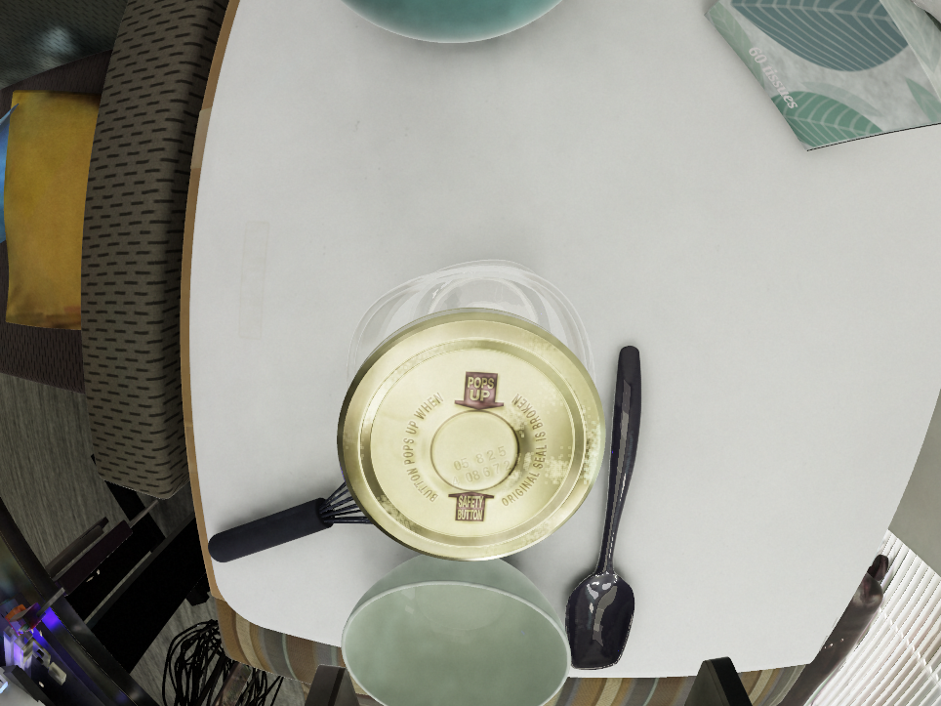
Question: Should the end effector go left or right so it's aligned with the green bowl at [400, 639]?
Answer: To center on the green bowl at [400, 639], the arm must translate left.

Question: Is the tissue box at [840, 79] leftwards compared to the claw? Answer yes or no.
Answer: No

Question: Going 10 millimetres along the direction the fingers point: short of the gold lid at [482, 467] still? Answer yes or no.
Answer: Yes

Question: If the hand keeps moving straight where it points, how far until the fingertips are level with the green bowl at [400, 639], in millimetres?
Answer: The fingertips would draw level with the green bowl at [400, 639] after a forward move of 169 millimetres.

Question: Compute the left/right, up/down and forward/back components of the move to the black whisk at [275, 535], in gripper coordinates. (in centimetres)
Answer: The fingertips will meet the black whisk at [275, 535] after a gripper-frame move of 16.0 centimetres left, 8.4 centimetres down and 16.6 centimetres forward.

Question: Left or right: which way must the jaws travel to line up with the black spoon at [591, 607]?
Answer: The black spoon at [591, 607] lies to the gripper's right.

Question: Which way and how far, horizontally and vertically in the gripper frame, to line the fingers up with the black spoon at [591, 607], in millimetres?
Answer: To center the black spoon at [591, 607] on the tool axis, the gripper moves 64 millimetres right and 163 millimetres down.

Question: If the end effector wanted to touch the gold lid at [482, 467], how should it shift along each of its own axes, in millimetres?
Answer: The fingertips will meet the gold lid at [482, 467] after a gripper-frame move of 11 millimetres left, 47 millimetres up and 21 millimetres forward.

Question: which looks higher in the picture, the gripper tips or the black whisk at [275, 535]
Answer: In the picture, the black whisk at [275, 535] appears higher than the gripper tips.

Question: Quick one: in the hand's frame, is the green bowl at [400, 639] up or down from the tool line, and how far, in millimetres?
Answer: The gripper's vertical error to the green bowl at [400, 639], expressed in its own frame, is 180 millimetres down.

